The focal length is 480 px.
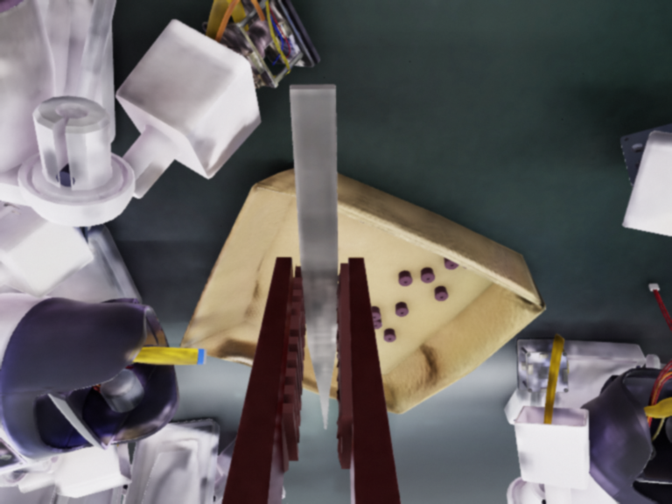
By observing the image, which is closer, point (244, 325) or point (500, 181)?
point (500, 181)

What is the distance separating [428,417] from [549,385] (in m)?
0.230

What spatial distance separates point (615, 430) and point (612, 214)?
0.180 metres

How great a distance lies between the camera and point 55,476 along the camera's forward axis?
40.9 cm

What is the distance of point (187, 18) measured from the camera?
303 mm

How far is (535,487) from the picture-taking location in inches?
17.62

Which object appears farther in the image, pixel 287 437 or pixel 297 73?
pixel 297 73

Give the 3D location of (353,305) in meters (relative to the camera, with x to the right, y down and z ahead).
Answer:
(0.004, 0.012, 0.110)

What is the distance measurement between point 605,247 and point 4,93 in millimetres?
448

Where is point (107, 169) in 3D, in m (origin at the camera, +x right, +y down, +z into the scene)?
(-0.101, -0.036, 0.213)

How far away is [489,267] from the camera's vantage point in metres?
0.394

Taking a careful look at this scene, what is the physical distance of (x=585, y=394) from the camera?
0.528 meters

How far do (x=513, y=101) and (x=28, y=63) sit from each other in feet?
0.950

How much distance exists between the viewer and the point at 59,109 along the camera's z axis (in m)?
0.198

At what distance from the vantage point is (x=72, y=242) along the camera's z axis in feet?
1.162

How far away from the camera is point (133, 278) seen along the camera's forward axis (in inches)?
18.07

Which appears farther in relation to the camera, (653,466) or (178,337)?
(178,337)
